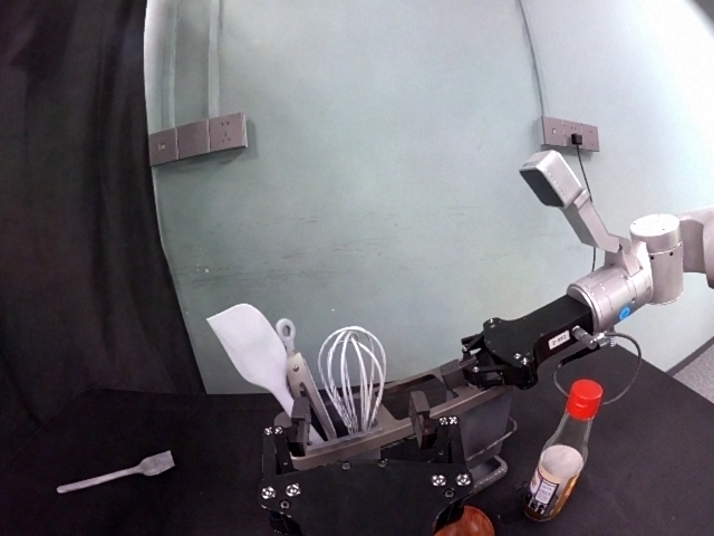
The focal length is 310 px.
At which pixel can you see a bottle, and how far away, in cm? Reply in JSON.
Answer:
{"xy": [551, 497], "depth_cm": 20.2}

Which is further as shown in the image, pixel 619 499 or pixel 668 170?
pixel 668 170

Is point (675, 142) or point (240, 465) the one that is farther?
point (675, 142)

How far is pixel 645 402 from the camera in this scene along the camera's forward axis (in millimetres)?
322

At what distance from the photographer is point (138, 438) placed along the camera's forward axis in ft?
1.218

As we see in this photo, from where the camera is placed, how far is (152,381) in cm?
70.1

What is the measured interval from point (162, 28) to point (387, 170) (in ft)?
2.537

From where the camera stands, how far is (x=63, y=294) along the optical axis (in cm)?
50.5

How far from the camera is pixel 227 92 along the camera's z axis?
0.649 metres

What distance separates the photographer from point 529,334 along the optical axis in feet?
0.761

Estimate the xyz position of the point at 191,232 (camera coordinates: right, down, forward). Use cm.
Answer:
(-42.2, -8.9, 71.8)

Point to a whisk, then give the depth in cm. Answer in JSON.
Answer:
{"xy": [351, 329], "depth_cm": 20.2}

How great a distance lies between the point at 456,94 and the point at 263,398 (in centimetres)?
83.8

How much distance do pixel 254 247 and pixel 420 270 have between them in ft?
1.395

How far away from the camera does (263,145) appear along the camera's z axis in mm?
693

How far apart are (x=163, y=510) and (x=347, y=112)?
0.838 metres

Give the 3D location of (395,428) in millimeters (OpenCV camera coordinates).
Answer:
(28, 118, 210)

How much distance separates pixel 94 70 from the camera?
0.468 m

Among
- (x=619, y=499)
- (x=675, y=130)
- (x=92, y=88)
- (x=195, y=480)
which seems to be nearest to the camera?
(x=619, y=499)

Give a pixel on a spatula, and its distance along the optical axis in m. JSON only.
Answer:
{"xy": [251, 346], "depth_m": 0.205}

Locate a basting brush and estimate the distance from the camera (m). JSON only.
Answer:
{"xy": [158, 462], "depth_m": 0.318}
